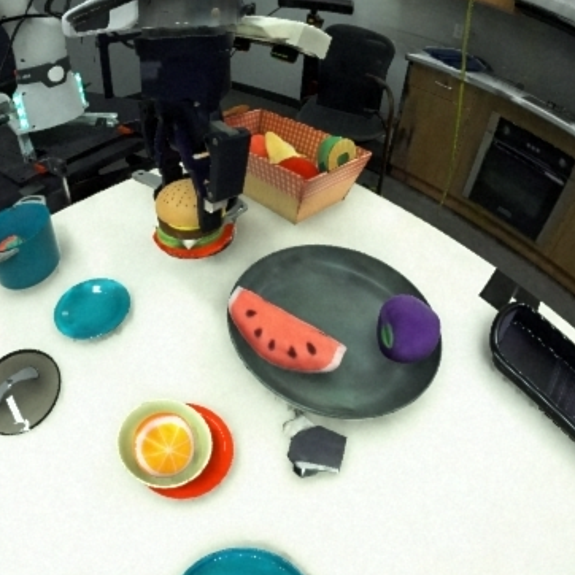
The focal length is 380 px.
Which lies at a shorter distance from the camera: the spot at pixel [561, 548] or the teal pot at [19, 272]?
Answer: spot at pixel [561, 548]
Based on this photo, what's the distance between the halved orange at [167, 439] and the red checkered basket at [294, 202], in centimeters? Just the number.
Answer: 38.5
the camera and the red checkered basket at [294, 202] more than 78 centimetres apart? (Y/N)
Answer: N
For this image, determine the depth of the lid at [30, 393]. Give it in centimeters. Just the number.
Answer: 31.7
Determine the additional camera distance of the chair at [347, 69] over the toy hamburger at [180, 215]. Give it in centimeters. Just the number.
Answer: 157.1
Can you see whether the halved orange at [167, 439] or the spot at pixel [43, 304] is farther from the camera?
Answer: spot at pixel [43, 304]
